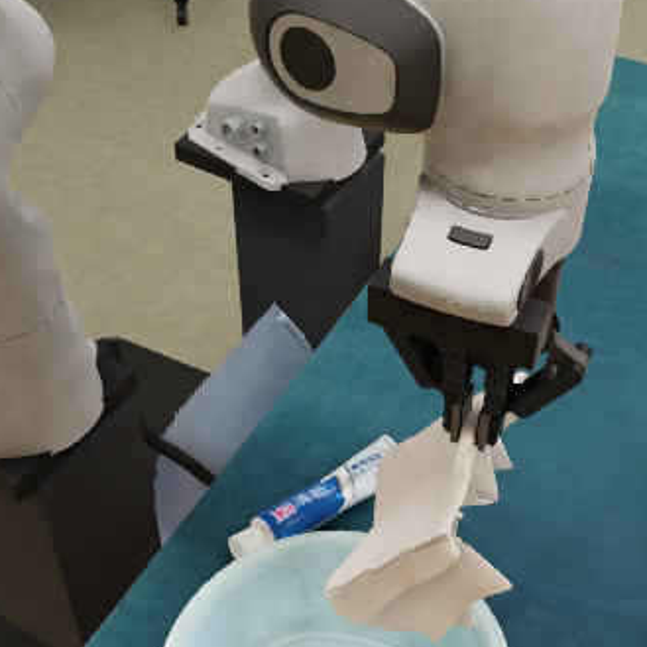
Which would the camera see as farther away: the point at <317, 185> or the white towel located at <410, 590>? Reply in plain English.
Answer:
Depth comparison of the point at <317, 185> and the white towel located at <410, 590>: the farther is the point at <317, 185>.
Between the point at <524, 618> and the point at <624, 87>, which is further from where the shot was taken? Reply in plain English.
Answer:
Comparing the point at <524, 618> and the point at <624, 87>, the more distant object is the point at <624, 87>.
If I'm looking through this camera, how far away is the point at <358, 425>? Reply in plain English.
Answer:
Looking through the camera, the point at <358, 425> is about 111.5 centimetres away.
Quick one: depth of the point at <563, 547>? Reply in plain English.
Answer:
From the viewpoint of this photo, the point at <563, 547> is 100.8 centimetres away.
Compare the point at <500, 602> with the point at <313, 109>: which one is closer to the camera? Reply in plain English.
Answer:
Measured from the camera, the closer of the point at <500, 602> and the point at <313, 109> is the point at <313, 109>.
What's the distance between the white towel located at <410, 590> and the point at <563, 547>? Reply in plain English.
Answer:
The vector from the white towel located at <410, 590> to the point at <563, 547> has a length of 31.8 centimetres.
